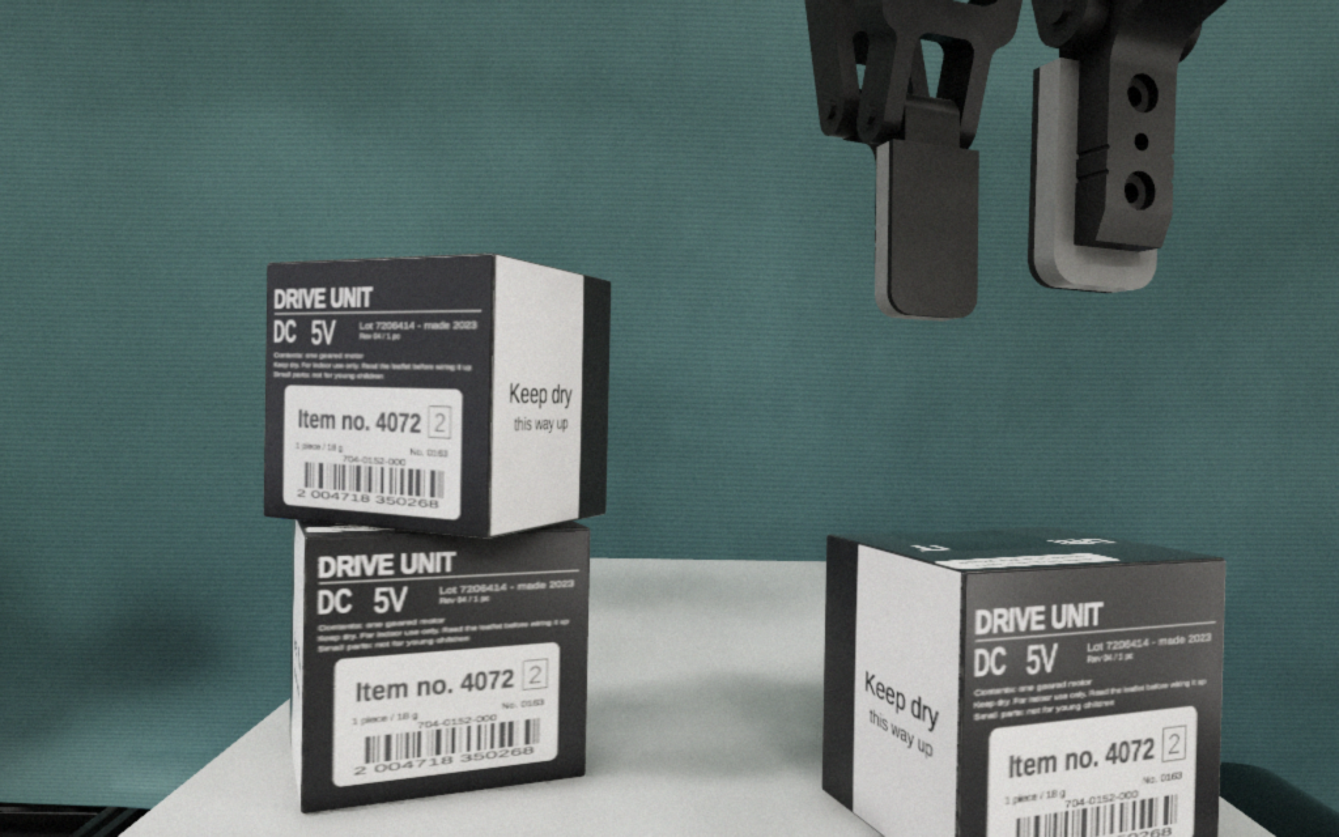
| range to the black box near 360,372 | 202 mm |
| width of the black box near 360,372 | 73 mm |
